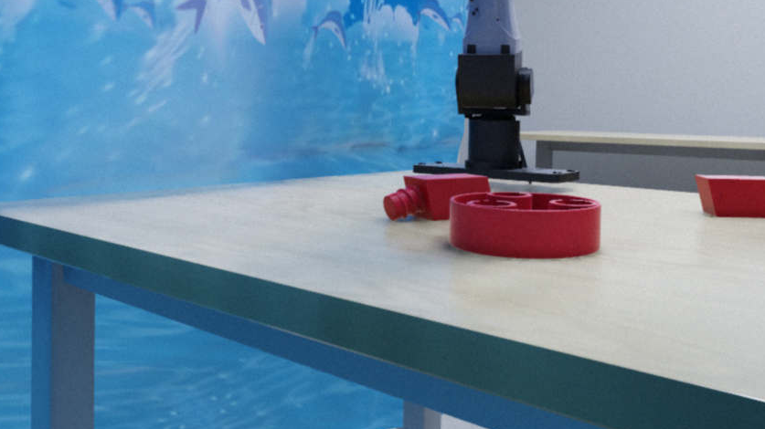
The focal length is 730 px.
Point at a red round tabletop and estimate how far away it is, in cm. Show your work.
Pixel: (496, 234)
Opposite edges: (449, 223), (600, 227)
Size in the image = √((600 − 449)² + (227 − 223)²) = 151 px
Actual size ≈ 9.7 cm
Distance from the camera = focal length × actual size ÷ size in the image = 730 × 9.7 ÷ 151 = 46.9 cm
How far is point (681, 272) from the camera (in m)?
0.41
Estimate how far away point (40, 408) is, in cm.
63.5
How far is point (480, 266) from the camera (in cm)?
42.0
